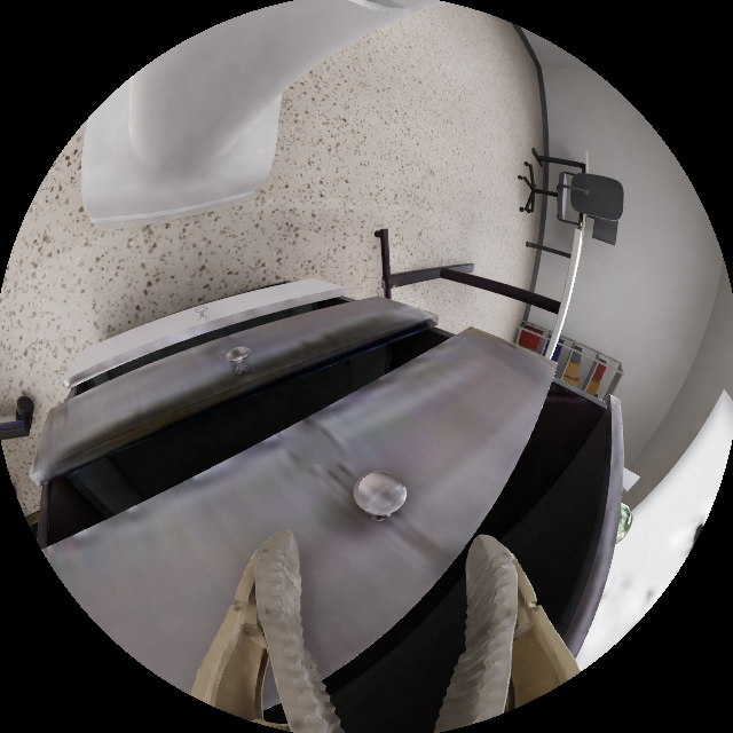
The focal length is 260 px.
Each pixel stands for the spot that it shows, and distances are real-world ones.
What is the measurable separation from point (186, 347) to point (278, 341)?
340 millimetres

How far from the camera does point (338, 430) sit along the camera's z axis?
7.26 inches

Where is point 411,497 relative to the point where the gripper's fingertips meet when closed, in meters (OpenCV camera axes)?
(0.018, -0.002, 0.042)

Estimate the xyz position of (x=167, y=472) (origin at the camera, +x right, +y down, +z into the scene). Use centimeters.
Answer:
(-33.5, 17.8, 31.7)

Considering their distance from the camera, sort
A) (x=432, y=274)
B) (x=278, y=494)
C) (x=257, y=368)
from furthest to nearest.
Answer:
(x=432, y=274), (x=257, y=368), (x=278, y=494)

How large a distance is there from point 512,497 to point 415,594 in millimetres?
396

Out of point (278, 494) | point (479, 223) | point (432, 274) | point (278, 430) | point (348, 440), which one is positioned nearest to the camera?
point (278, 494)

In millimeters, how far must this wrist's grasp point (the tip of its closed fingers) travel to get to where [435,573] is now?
35

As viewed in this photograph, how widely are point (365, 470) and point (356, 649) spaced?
0.108 m

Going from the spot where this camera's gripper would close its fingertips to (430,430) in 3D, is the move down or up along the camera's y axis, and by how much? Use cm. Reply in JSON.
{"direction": "up", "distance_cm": 3.2}

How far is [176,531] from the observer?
10.0 centimetres

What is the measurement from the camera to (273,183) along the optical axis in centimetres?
58.5

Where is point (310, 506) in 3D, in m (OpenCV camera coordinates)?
(-0.032, 0.080, 0.130)

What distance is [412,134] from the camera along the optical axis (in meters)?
0.812

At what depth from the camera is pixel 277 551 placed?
72 millimetres

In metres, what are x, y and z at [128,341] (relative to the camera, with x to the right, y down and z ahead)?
(-0.427, -0.044, 0.321)

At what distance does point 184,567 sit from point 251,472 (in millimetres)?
78

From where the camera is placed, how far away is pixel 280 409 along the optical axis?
45.4cm

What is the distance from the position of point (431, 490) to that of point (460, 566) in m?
0.643

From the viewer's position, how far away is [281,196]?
622 mm

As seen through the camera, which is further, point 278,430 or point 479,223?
point 479,223

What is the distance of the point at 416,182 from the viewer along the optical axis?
962 mm

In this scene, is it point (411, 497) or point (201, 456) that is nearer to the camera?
point (411, 497)

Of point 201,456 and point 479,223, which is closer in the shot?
point 201,456

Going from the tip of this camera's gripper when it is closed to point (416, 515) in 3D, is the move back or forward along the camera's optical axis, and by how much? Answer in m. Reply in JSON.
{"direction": "forward", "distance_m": 0.032}

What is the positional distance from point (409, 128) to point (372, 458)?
1291 mm

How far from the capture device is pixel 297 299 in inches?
18.67
